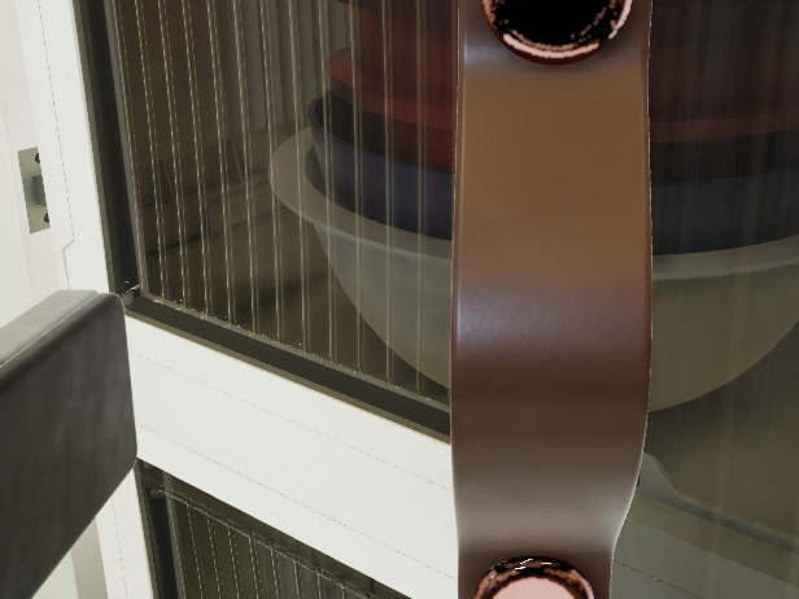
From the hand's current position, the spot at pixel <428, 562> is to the left.
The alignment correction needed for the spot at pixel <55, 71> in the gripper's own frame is 15.1 cm left and 1.7 cm up.
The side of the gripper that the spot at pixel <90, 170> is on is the left.
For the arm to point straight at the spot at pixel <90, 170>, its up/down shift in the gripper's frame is 1.6 cm down.
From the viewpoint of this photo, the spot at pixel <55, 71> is 32.1 cm away.
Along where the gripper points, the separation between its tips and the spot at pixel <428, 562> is 13.9 cm.
